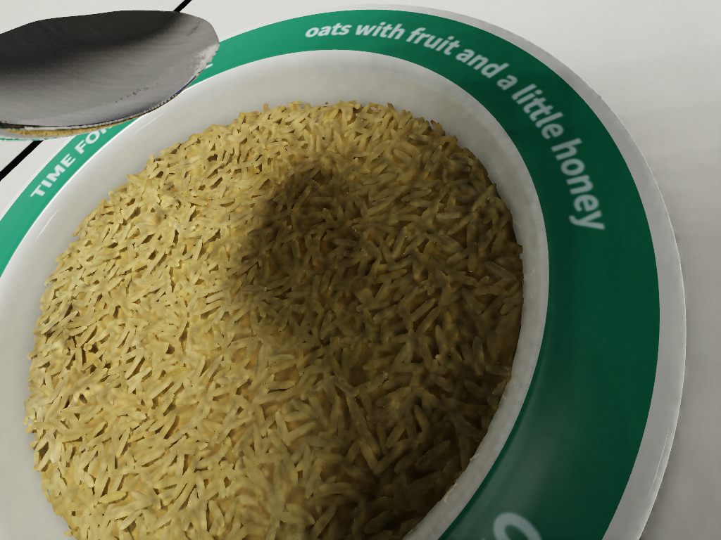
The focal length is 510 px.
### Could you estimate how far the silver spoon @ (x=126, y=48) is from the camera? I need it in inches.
3.5 inches.

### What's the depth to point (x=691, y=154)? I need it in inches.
5.3 inches.

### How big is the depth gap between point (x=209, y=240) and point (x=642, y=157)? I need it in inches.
1.5 inches.

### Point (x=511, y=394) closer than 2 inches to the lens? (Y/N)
N.

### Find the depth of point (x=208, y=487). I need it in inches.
3.7 inches.

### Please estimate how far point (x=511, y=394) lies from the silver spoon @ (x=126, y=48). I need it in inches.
3.4 inches.

